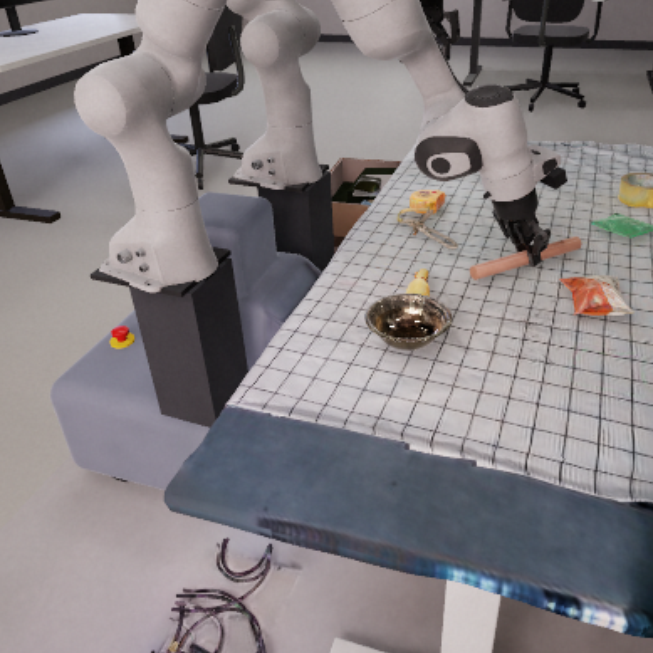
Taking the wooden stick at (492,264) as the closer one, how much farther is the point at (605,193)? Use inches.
about 11.5 inches
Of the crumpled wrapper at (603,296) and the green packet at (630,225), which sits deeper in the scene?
the green packet
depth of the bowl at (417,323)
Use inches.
about 39.1 inches
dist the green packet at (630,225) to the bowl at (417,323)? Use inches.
about 21.6 inches
